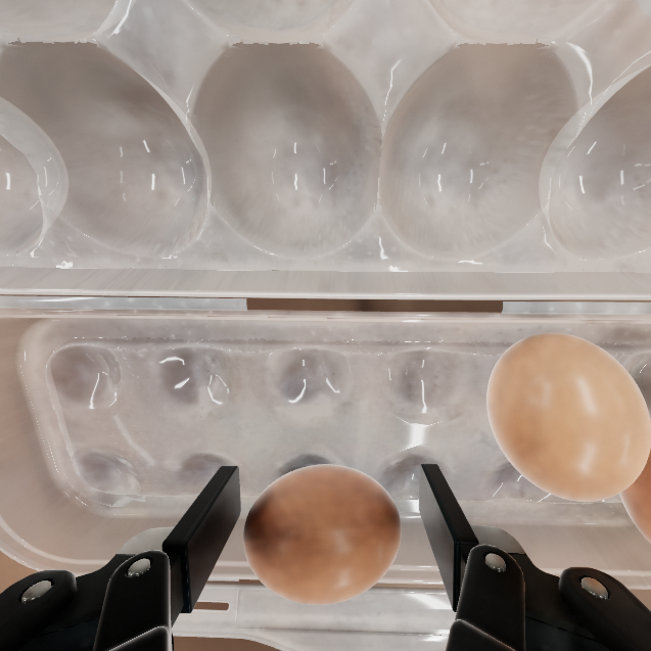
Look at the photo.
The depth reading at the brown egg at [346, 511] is 9.2 cm.
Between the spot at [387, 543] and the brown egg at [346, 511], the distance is 1.7 cm.
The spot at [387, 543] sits 9.0 cm from the camera.
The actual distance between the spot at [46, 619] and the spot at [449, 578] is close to 9.5 cm.
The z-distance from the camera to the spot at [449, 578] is 7.6 cm.
